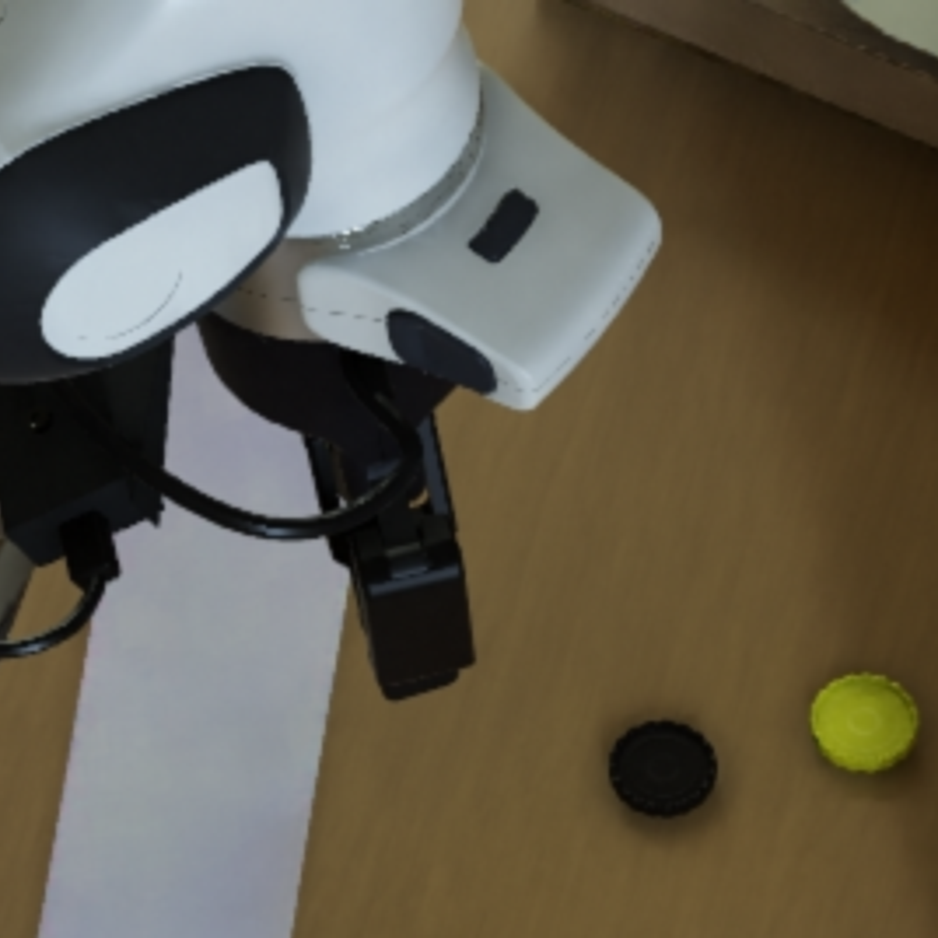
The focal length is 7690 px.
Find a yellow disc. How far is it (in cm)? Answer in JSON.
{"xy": [862, 708], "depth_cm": 228.7}
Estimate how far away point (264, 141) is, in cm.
186.5
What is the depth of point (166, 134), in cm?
185.2
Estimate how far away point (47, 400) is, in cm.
197.5
